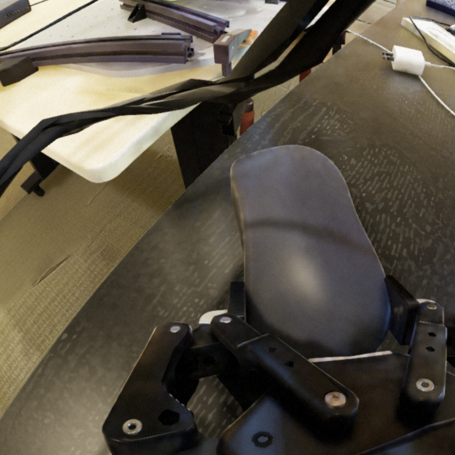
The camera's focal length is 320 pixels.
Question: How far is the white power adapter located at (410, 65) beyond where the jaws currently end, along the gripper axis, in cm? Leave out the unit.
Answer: 24.8

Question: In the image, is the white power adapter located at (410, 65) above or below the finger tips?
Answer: above

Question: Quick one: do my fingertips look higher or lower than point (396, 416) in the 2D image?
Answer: higher

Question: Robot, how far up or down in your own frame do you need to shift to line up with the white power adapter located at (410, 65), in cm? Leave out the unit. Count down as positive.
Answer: -20.7

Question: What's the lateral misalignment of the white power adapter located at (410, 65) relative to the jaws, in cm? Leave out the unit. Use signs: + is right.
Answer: 18.7

